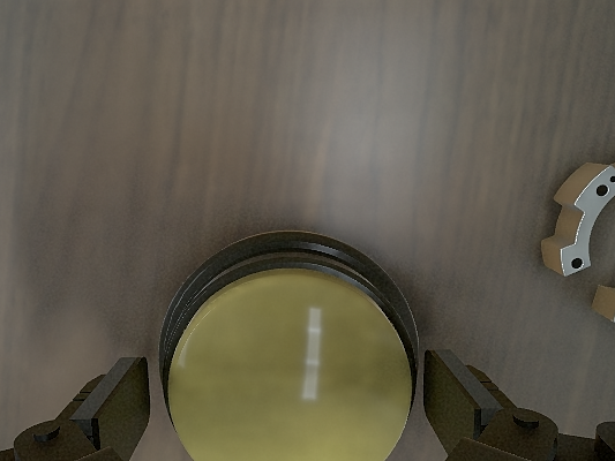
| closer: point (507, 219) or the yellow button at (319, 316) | The yellow button at (319, 316) |
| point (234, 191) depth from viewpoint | 0.155 meters |
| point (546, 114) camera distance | 0.157 meters |
